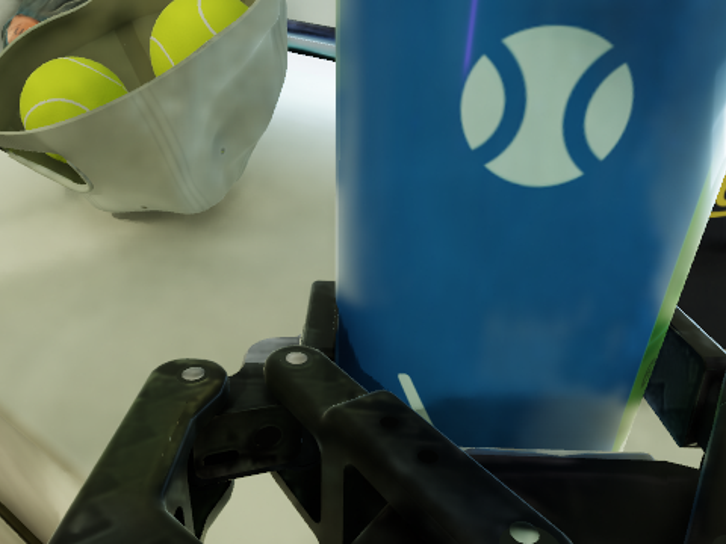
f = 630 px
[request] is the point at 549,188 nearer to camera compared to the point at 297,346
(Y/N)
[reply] Y
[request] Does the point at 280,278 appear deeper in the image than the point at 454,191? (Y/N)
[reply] Y
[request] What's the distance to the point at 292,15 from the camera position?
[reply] about 62.3 cm
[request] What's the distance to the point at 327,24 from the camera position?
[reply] about 60.4 cm
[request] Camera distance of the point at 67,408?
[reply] about 24.7 cm
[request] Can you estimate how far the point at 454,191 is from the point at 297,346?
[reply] about 4.4 cm
